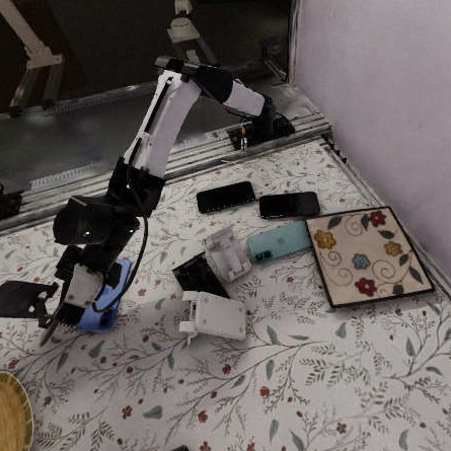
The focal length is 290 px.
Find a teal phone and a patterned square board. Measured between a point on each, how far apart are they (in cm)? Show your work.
Teal phone: at (291, 244), depth ≈ 66.3 cm
Patterned square board: at (379, 262), depth ≈ 62.4 cm
Difference in the image plane ≈ 18.5 cm
Depth difference = 66.3 − 62.4 = 3.9 cm
Distance = √(difference in the image plane² + depth difference²) = √(18.5² + 3.9²) = 18.9 cm
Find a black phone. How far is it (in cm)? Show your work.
Pixel: (279, 205)
Edge pixels: (259, 208), (318, 202)
Span in pixels = √((318 − 259)² + (208 − 202)²) = 59 px
Physical span ≈ 14.7 cm
Distance = focal length × physical span / span in pixels = 290 × 14.7 / 59 = 72.3 cm
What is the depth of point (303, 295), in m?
0.596
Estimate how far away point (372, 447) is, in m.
0.443
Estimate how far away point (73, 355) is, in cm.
54.6
